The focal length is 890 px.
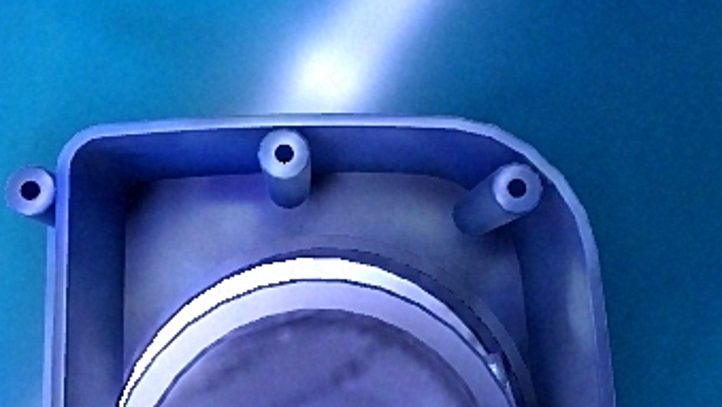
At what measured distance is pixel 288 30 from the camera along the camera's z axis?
154mm

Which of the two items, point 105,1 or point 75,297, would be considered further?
point 105,1

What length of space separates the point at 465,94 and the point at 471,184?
0.123ft

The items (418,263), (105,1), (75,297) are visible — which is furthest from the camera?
(105,1)

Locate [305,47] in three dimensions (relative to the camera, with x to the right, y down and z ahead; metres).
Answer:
(-0.010, -0.027, 0.154)

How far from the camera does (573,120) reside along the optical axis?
15.6cm

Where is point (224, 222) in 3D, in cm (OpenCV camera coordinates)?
(-1.9, 0.3, 12.3)

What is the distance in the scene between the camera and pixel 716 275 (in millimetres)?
154

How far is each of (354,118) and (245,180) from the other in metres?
0.030

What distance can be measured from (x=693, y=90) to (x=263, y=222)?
3.27 inches

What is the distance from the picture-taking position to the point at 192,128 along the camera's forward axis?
0.321ft

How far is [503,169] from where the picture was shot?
9.9cm

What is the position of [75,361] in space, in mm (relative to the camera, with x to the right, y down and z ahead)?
(-31, 17, 97)

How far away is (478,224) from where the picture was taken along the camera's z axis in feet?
0.373

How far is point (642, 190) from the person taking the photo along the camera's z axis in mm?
155

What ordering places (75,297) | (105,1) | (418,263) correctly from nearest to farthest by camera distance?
(75,297)
(418,263)
(105,1)

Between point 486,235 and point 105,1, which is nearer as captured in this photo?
point 486,235

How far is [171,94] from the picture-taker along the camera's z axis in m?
0.151

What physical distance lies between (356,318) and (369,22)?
76 millimetres

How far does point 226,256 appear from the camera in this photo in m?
0.122

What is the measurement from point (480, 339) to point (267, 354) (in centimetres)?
3.4

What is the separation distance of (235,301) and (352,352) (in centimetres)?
1.4

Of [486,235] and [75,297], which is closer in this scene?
[75,297]
